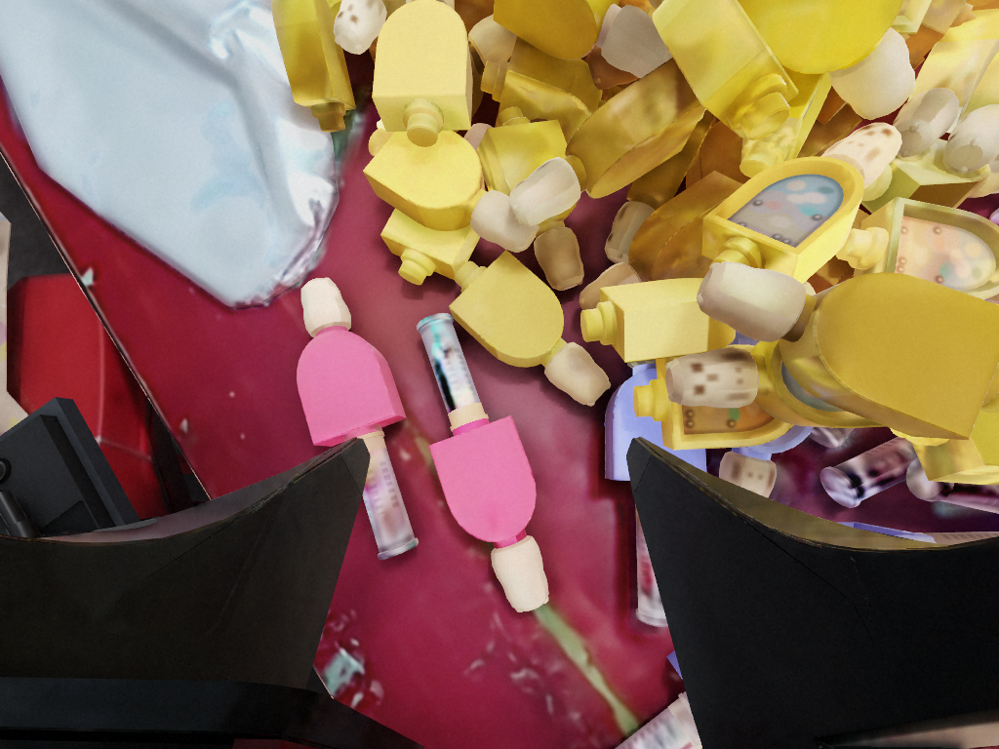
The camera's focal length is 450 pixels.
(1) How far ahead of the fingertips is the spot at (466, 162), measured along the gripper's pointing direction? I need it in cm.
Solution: 17.7 cm
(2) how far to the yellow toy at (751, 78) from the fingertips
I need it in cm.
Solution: 17.1 cm
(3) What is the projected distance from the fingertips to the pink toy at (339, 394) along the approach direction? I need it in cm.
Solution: 8.3 cm
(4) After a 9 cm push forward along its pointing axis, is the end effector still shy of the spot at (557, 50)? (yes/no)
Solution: yes
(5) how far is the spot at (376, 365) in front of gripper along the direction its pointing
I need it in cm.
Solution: 9.7 cm
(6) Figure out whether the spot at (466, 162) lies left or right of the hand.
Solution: left
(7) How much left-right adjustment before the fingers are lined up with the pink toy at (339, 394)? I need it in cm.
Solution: left by 9.3 cm
